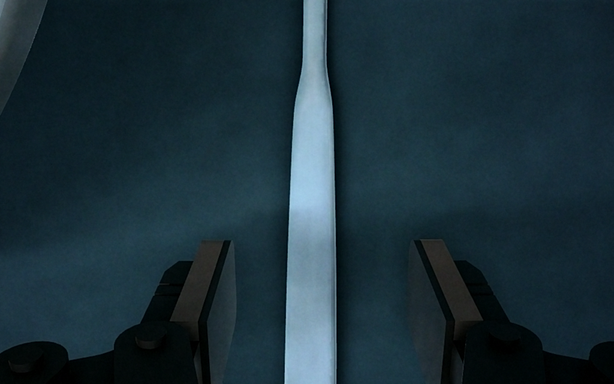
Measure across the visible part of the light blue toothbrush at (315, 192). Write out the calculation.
Real size ~ 1.2 cm
Endpoints: (290, 192), (335, 192)
Apparent size = 335 - 290 = 45 px
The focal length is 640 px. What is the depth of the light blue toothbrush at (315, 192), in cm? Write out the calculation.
Depth = focal length * real size / apparent size = 640 * 1.2 / 45 = 17.1 cm
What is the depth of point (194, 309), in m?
0.116
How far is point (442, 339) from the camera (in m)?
0.115
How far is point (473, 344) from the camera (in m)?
0.104
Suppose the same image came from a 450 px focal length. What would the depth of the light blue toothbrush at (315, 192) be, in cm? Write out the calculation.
Depth = focal length * real size / apparent size = 450 * 1.2 / 45 = 12.0 cm
